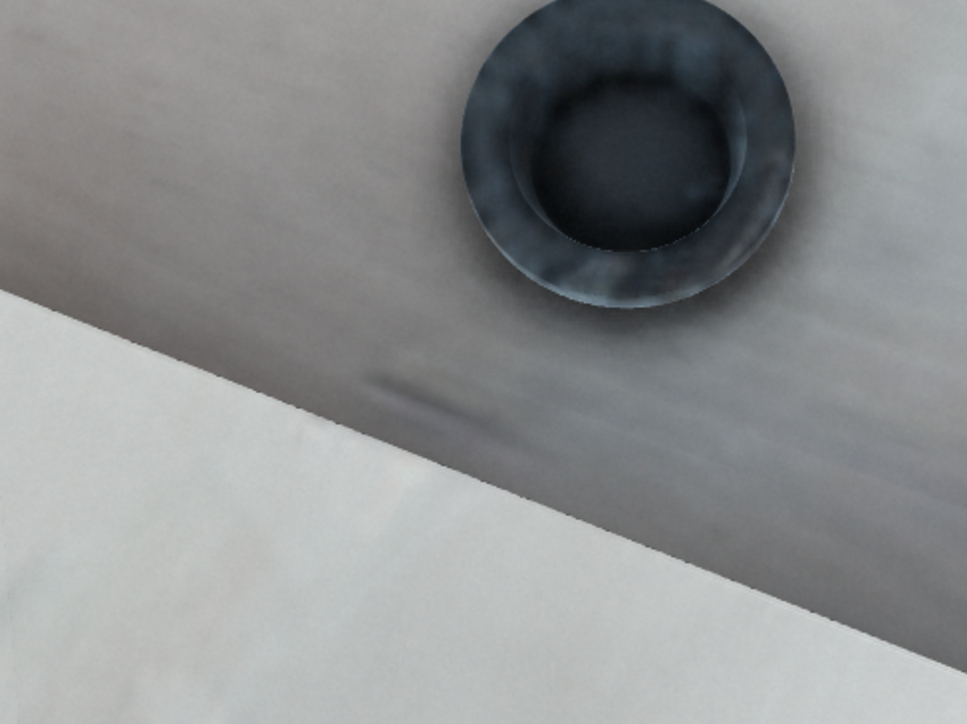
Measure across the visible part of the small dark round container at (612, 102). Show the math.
True size ~ 4.0 cm
Opposite edges: (460, 145), (796, 145)
Apparent size = 796 - 460 = 336 px
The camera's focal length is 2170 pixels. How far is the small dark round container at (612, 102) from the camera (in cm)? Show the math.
Depth = focal length * true size / apparent size = 2170 * 4.0 / 336 = 25.8 cm
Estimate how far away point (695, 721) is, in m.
0.25
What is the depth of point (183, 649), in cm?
25.2
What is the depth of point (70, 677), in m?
0.25
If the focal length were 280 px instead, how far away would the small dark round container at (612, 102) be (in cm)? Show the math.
Depth = focal length * true size / apparent size = 280 * 4.0 / 336 = 3.3 cm
